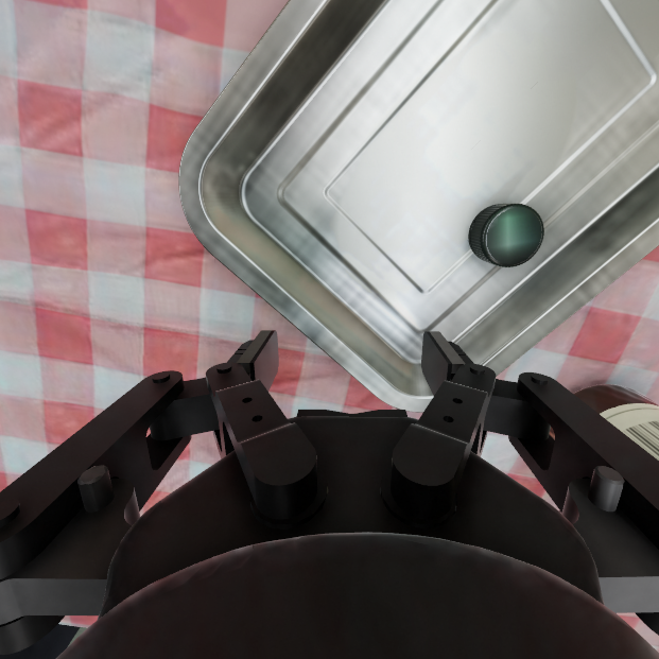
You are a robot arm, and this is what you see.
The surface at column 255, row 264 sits 15 cm from the camera.
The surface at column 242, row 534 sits 6 cm from the camera.
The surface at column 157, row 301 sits 18 cm from the camera.
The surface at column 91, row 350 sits 19 cm from the camera.
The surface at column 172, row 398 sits 10 cm from the camera.
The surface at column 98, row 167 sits 15 cm from the camera.
